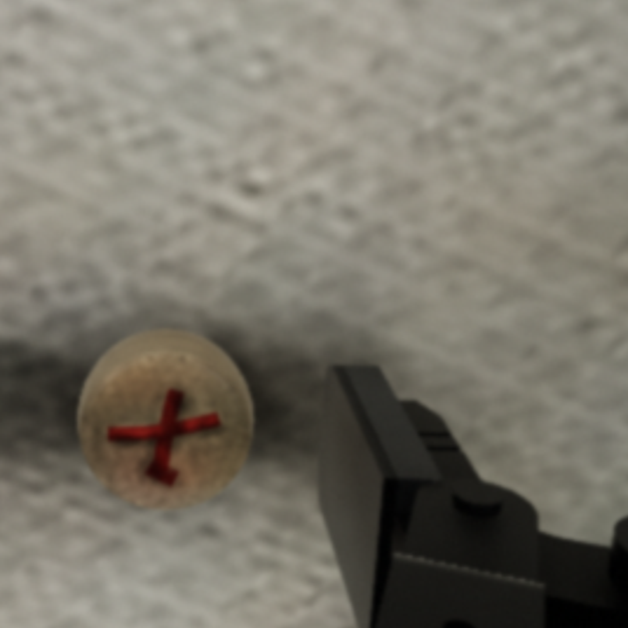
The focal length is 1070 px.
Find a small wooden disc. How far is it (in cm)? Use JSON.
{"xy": [165, 427], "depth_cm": 15.1}
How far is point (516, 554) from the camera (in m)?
0.100
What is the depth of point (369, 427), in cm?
12.9
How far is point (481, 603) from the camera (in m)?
0.084
